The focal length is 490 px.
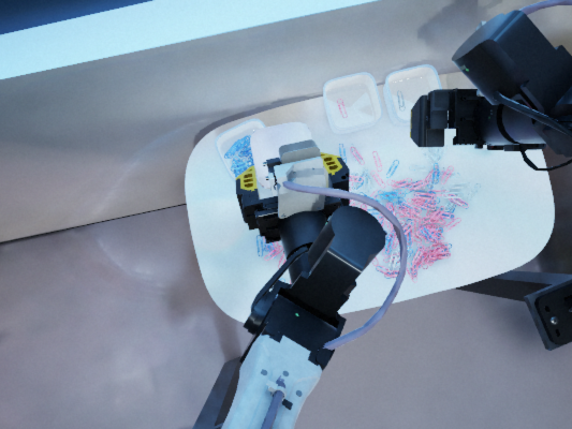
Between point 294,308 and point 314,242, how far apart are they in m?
0.066

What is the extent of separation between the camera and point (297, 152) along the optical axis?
0.505m

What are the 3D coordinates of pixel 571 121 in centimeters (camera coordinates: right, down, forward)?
(22.1, -7.2, 37.4)

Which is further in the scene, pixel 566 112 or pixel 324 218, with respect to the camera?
pixel 324 218

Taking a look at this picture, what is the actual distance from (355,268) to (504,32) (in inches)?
9.18

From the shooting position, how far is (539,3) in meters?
0.475

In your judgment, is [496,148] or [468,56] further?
[496,148]

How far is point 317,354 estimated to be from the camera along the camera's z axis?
427 millimetres

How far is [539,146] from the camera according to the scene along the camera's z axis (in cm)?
56.7

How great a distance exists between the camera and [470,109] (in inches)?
21.12

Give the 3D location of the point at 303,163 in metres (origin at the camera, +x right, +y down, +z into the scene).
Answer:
(0.018, -0.053, 0.503)

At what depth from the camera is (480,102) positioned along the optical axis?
0.532 meters

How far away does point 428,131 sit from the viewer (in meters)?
0.557

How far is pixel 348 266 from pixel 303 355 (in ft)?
0.283

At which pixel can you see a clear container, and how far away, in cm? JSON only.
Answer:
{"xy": [355, 101], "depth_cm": 71.9}

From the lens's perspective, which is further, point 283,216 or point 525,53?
point 283,216

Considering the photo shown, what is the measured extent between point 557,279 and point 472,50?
52.5cm

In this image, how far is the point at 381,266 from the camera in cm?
69.7
